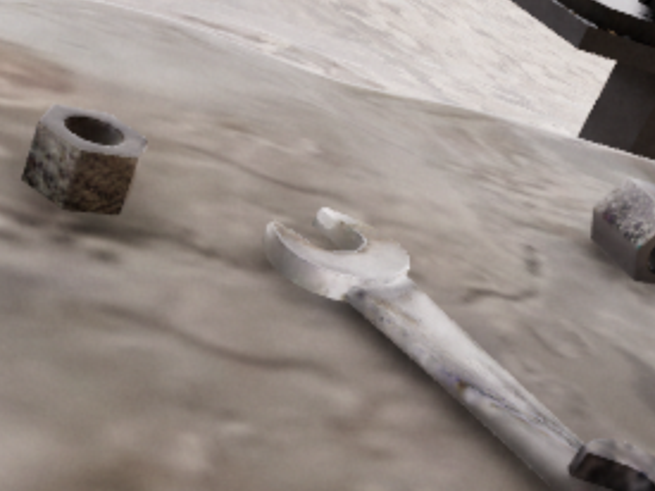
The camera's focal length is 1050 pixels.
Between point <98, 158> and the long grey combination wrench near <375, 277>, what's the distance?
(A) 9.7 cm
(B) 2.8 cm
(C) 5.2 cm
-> C
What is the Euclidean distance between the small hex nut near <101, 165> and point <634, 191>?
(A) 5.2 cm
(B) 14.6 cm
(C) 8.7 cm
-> B
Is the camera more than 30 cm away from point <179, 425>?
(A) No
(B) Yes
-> A
